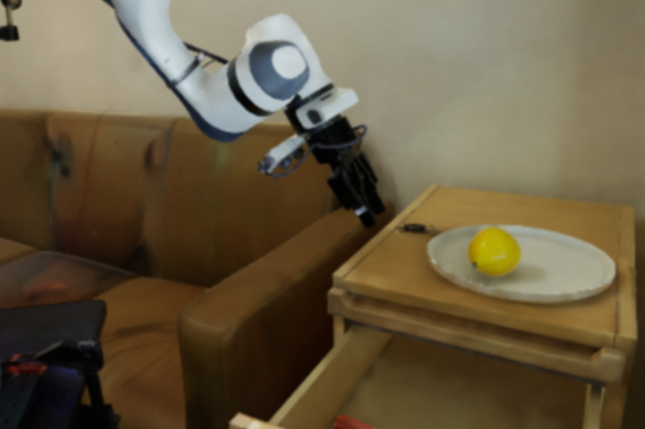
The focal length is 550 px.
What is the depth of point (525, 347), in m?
0.704
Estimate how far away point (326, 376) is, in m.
0.778
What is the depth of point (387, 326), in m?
0.799
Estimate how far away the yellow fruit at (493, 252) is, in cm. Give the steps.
Real span: about 7.1 cm
Endpoints: (475, 234), (511, 270)
Apparent span = sqrt((511 - 475)^2 + (270 - 234)^2) = 51 px
Depth = focal length * real span / apparent span = 550 * 7.1 / 51 = 76.6 cm
